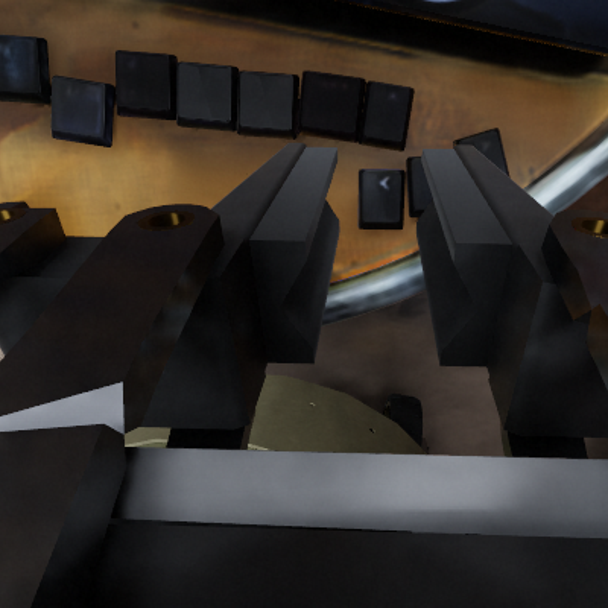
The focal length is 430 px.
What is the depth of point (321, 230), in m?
0.096
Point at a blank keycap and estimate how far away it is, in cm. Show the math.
Location: (274, 116)
Edge pixels: (264, 136), (269, 73)
Apparent size = sqrt((269 - 264)^2 + (136 - 73)^2) = 63 px
Physical size ≈ 1.7 cm
Distance from the camera = focal length * physical size / apparent size = 430 * 1.7 / 63 = 11.6 cm
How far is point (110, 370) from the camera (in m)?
0.027
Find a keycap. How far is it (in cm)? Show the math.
Location: (383, 189)
Edge pixels: (380, 229), (382, 169)
Apparent size = sqrt((382 - 380)^2 + (229 - 169)^2) = 60 px
Physical size ≈ 1.8 cm
Distance from the camera = focal length * physical size / apparent size = 430 * 1.8 / 60 = 12.9 cm
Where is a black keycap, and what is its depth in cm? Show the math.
Location: (140, 90)
Edge pixels: (115, 84), (176, 85)
Apparent size = sqrt((176 - 115)^2 + (85 - 84)^2) = 61 px
Physical size ≈ 1.7 cm
Distance from the camera = focal length * physical size / apparent size = 430 * 1.7 / 61 = 12.0 cm
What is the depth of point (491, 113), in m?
0.126
